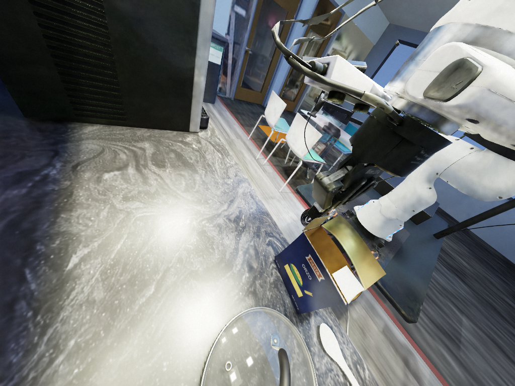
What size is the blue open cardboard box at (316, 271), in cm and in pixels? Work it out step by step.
Actual size ~ 17.2 cm
Edges: (287, 291), (363, 240)
Size in pixels = sqrt((363 - 287)**2 + (291 - 240)**2) = 92 px
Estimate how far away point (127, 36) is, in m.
0.339
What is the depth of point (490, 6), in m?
0.098
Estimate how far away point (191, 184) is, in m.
0.408
